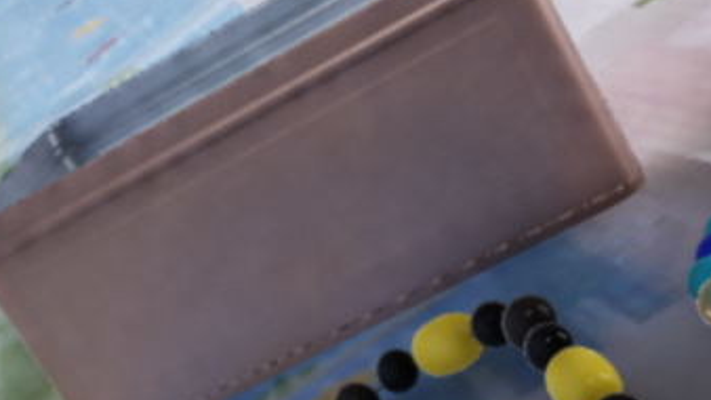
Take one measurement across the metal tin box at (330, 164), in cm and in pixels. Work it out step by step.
True size ~ 14.5 cm
Edges: (23, 341), (567, 29)
Apparent size = sqrt((567 - 23)**2 + (341 - 29)**2) = 627 px
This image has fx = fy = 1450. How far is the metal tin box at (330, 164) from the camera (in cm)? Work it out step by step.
Depth = focal length * true size / apparent size = 1450 * 14.5 / 627 = 33.5 cm
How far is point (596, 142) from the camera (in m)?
0.32
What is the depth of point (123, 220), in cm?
33.4
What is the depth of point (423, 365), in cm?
28.4
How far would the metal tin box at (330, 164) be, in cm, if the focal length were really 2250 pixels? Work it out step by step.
Depth = focal length * true size / apparent size = 2250 * 14.5 / 627 = 52.0 cm
